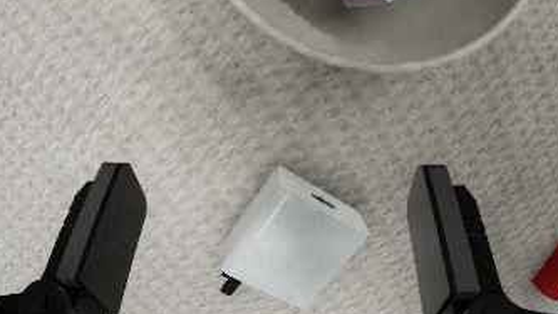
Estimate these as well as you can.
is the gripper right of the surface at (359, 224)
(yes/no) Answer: No.
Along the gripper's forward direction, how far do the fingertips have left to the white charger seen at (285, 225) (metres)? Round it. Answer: About 0.02 metres.
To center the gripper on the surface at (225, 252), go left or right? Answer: Left.
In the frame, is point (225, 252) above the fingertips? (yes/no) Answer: No.
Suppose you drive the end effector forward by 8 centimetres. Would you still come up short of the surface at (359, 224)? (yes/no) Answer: No.
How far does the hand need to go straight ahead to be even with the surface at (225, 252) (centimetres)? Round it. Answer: About 2 centimetres.
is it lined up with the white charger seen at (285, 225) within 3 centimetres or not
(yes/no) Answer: No.
